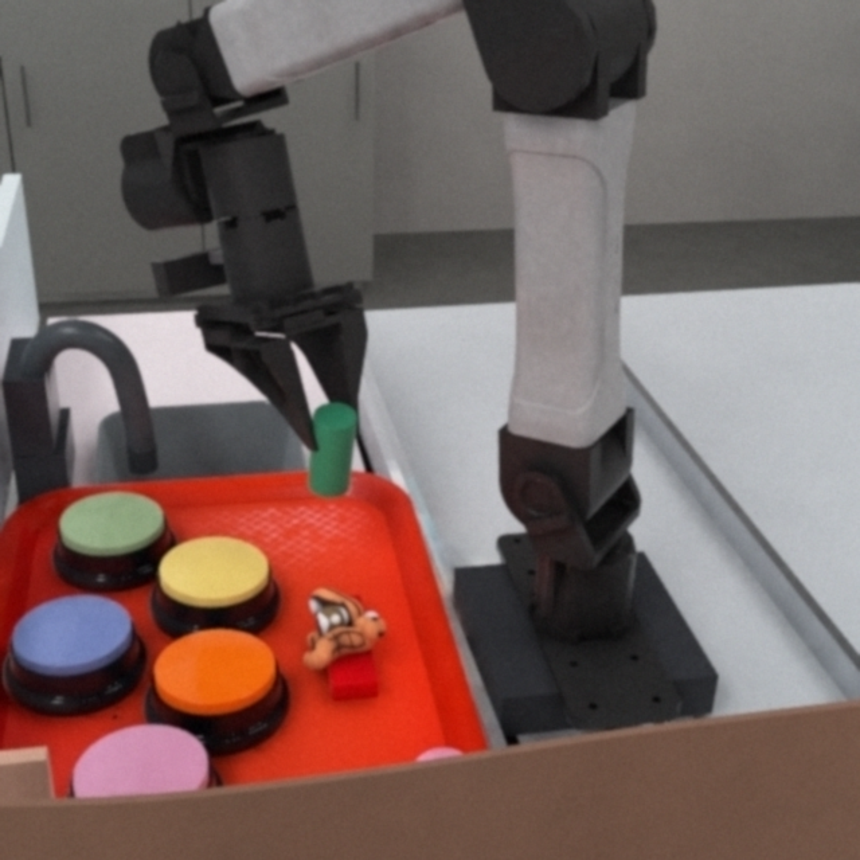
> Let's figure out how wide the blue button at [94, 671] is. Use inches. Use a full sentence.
Side to side, the width of the blue button at [94, 671] is about 3 in.
